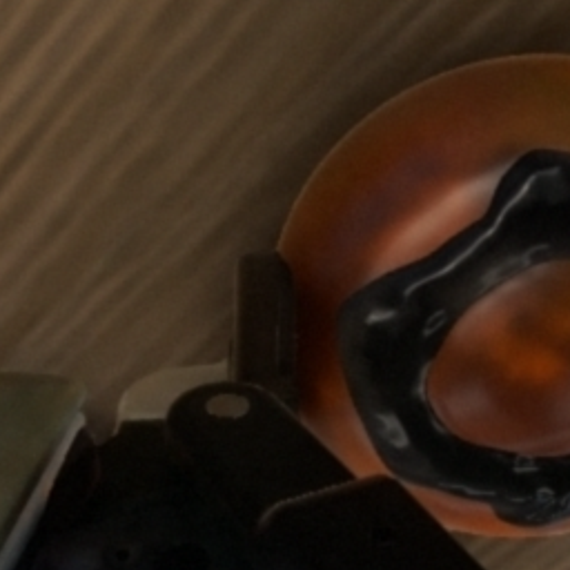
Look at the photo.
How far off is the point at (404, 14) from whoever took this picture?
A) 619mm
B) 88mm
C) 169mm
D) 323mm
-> C
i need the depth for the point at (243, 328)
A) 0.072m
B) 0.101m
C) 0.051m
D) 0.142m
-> D
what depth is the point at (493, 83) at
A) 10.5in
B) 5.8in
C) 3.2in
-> B
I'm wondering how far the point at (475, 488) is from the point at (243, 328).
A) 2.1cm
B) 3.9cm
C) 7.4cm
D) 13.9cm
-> B
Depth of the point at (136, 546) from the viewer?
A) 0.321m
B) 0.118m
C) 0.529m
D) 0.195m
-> B
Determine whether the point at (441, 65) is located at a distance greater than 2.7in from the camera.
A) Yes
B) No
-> A
